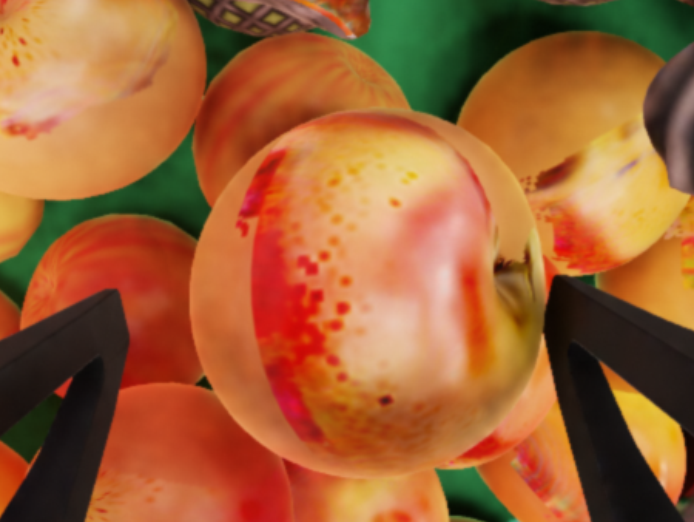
Q1. Find the depth of the orange apple at 357,246.
A1. About 10.5 centimeters.

Q2. How far does the camera sit from point 409,204?
A2. About 10.8 centimeters.

Q3. What distance is point 330,132 from the camera at?
A3. About 12.1 centimeters.

